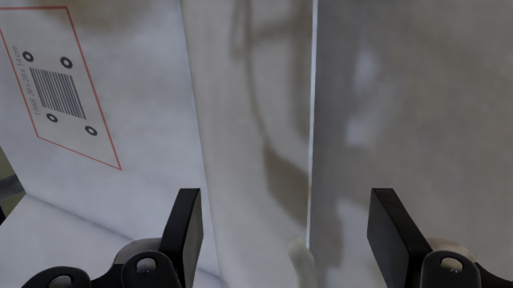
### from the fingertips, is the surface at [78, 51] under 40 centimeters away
Yes.

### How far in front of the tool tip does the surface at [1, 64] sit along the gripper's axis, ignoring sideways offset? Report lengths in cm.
Something like 23.3 centimeters.

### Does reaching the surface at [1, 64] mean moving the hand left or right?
It's left for the surface at [1, 64].

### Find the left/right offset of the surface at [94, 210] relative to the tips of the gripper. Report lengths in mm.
205 millimeters left.

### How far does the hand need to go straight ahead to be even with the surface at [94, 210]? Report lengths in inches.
10.5 inches in the pointing direction.

